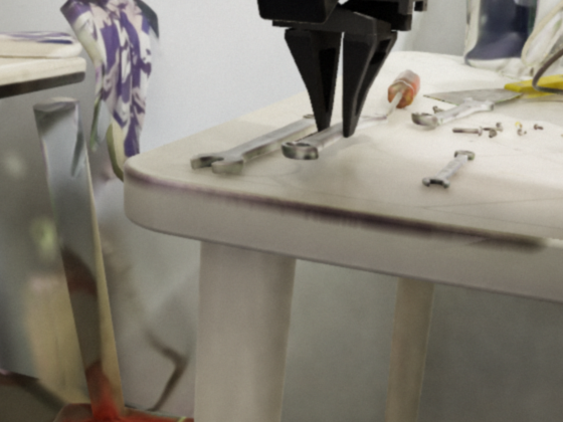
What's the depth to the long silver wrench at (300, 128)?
roughly 715 mm
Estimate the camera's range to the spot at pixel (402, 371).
roughly 1337 mm
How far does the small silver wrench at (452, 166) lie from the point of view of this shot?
roughly 633 mm
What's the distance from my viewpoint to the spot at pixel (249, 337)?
roughly 612 mm
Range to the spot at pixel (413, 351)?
roughly 1323 mm
